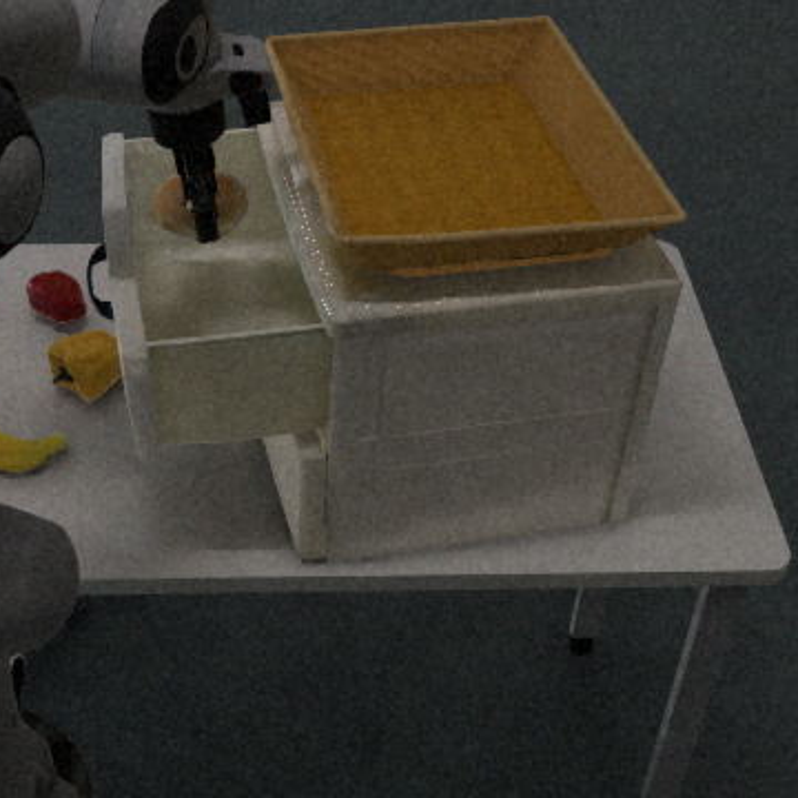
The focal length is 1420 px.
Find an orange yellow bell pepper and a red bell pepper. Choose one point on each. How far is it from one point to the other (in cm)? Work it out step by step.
Orange yellow bell pepper: pixel (76, 357), depth ≈ 167.1 cm
Red bell pepper: pixel (69, 302), depth ≈ 177.5 cm
Offset across the image ≈ 7.7 cm
Depth offset = 177.5 − 167.1 = 10.4 cm
Total distance = √(offset across the image² + depth offset²) = √(7.7² + 10.4²) = 12.9 cm
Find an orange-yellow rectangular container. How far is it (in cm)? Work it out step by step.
Position in the image: (526, 182)
Edge pixels: (303, 160), (627, 127)
Apparent size = √((627 − 303)² + (160 − 127)²) = 326 px
True size ≈ 33.5 cm
Distance = focal length × true size / apparent size = 1420 × 33.5 / 326 = 145.9 cm
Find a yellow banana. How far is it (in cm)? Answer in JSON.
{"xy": [18, 455], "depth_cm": 159.9}
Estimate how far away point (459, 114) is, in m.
1.55
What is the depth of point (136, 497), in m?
1.59
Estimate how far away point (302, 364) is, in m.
1.36
